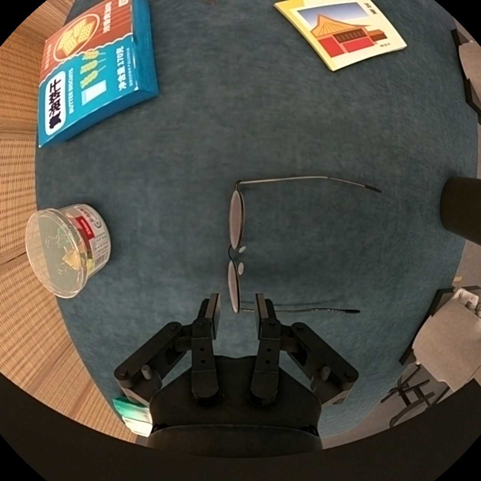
Reaching the eyeglasses located at (235, 227) means the fingers travel 0.2 cm to the left, 6.2 cm up and 2.4 cm forward.
With respect to the gripper tips, the lateral displacement of the book located at (359, 38) is 14.0 cm to the right.
To aim the arm at the point at (350, 305), jog it 15.0 cm to the right and 5.2 cm down.
Getting the TCP in line with the point at (291, 136) takes 5.3 cm to the right and 14.6 cm up.
Relative to the camera, the book located at (359, 38) sits at a depth of 13.7 cm.
The horizontal and vertical correction to target the point at (285, 105) is 4.7 cm to the right and 17.9 cm up.
